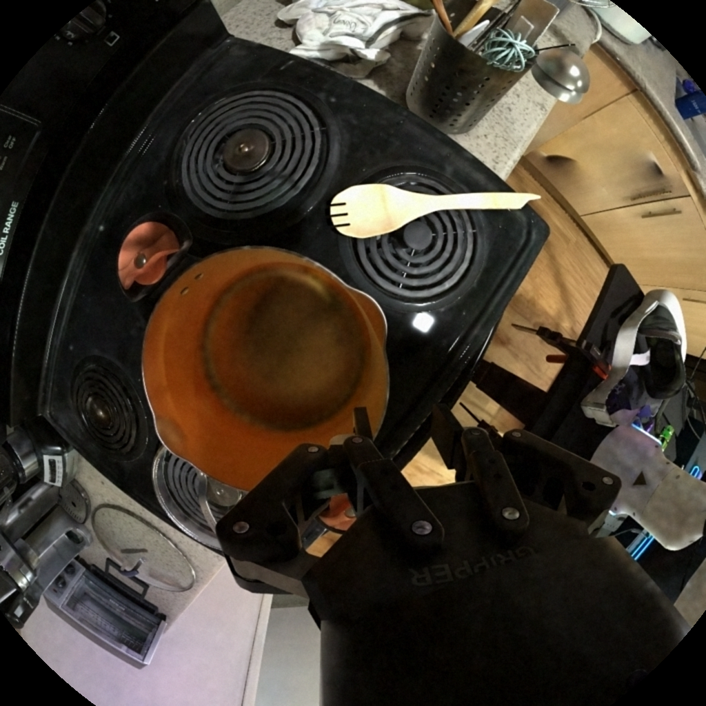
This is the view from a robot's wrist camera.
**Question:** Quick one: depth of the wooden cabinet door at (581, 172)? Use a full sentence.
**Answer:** The wooden cabinet door at (581, 172) is at a depth of 81.4 cm.

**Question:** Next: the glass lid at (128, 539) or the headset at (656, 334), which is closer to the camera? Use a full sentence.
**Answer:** Between the glass lid at (128, 539) and the headset at (656, 334), the one more in the foreground is the headset.

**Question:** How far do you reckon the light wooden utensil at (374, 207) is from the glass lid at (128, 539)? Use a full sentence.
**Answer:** A string stretched from the light wooden utensil at (374, 207) to the glass lid at (128, 539) would measure 81.3 cm.

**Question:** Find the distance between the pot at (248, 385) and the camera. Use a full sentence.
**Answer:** The estimated depth of the pot at (248, 385) from the camera is 36.6 cm.

